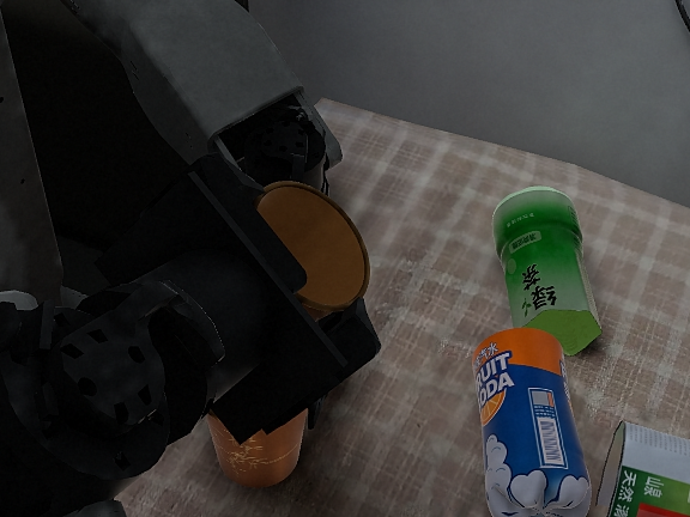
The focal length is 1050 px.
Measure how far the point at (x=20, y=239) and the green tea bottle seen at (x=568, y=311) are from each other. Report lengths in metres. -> 0.421
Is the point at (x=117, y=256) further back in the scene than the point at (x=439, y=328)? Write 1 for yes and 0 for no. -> 0
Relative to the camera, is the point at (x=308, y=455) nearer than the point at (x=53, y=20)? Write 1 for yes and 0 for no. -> 1
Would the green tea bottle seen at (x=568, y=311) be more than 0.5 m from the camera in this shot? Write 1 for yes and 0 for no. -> 1
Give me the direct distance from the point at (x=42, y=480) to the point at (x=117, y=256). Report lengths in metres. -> 0.160
